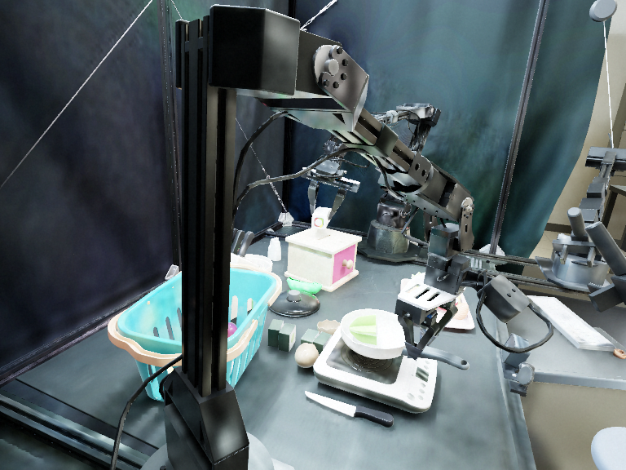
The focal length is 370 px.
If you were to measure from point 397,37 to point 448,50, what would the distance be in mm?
163

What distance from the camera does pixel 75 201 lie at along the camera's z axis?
2.084ft

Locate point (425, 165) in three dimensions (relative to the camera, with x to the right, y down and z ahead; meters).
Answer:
(0.116, -0.072, 0.379)

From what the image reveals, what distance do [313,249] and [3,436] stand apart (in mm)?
624

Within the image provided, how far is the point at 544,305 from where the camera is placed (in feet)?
4.635

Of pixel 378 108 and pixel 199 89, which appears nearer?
pixel 199 89

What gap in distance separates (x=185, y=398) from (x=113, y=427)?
293 millimetres

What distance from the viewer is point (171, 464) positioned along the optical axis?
33.7cm

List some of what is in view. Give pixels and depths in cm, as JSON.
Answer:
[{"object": "flat white slab", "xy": [571, 330], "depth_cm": 124.4}, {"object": "black pot lid", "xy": [288, 302], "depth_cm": 81.3}, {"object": "cream toy half eggshell", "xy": [307, 352], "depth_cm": 60.3}, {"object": "green food", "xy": [367, 325], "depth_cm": 59.7}, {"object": "toy paring knife", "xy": [373, 417], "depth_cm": 51.7}]

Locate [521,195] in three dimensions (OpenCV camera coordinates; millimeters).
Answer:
(656, -125, 1155)

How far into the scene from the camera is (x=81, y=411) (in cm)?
51.1

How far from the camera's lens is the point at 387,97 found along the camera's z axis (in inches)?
48.02

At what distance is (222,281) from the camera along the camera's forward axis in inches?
10.09

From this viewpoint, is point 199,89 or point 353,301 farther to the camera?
point 353,301

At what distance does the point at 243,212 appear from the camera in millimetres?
1169

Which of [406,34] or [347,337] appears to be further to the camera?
[406,34]

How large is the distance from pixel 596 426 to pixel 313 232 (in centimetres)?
103.2

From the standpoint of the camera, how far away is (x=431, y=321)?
0.480 metres
